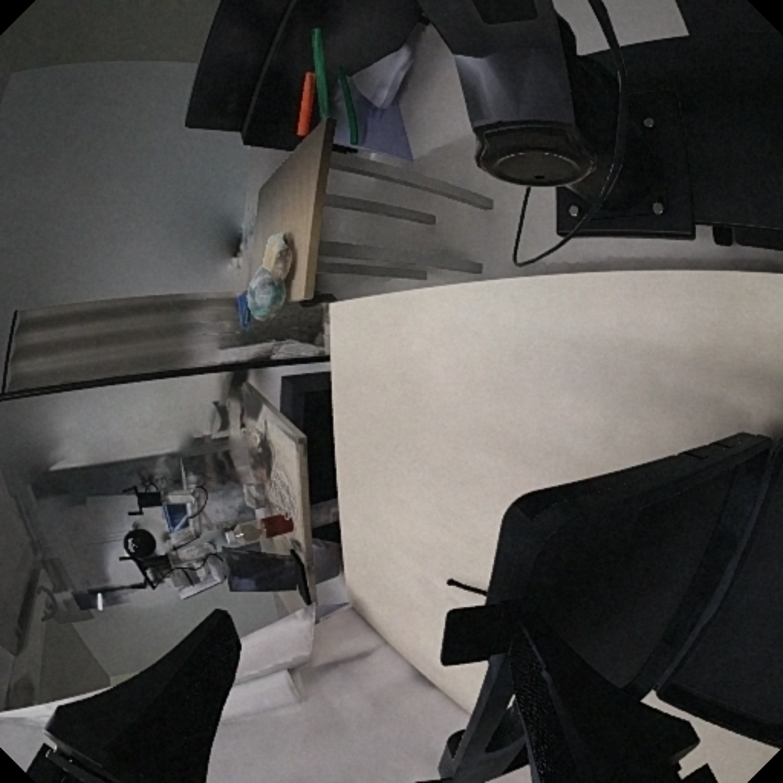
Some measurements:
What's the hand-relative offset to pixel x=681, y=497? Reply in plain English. The fingertips need to go 16.4cm to the right, 1.4cm up and 5.3cm forward.
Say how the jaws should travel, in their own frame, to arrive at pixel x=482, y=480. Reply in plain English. The hand-frame displacement from the fingertips to pixel x=482, y=480 is 11.4cm to the right, 9.3cm down and 29.9cm forward.
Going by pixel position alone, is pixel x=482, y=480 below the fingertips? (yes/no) No.
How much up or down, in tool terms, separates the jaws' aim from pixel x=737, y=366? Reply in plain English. Should be 8.1cm up.
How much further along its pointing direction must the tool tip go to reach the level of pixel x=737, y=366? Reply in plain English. Pixel x=737, y=366: 10.3cm.
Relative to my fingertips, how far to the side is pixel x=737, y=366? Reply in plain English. It comes to 26.1cm to the right.
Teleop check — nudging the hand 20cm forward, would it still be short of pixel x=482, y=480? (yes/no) yes
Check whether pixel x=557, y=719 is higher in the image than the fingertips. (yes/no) No.
